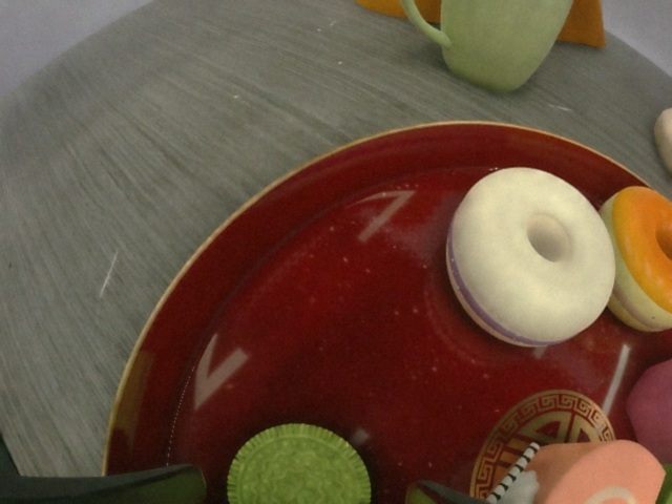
Operator: Please say if the surface at (352,427) is on the left or right of the tool.
Robot: Right.
Operator: In 3D, how far are the fingertips from the white donut at (542,243)? Report lengths in inches.
Robot: Roughly 4.6 inches.
Operator: Is the surface at (276,368) located at the right of the gripper, in this picture? (yes/no)
Robot: No.
Operator: How far away does the surface at (352,427) sit from the point where this was shot? Report lengths in inches.
Robot: Roughly 4.1 inches.
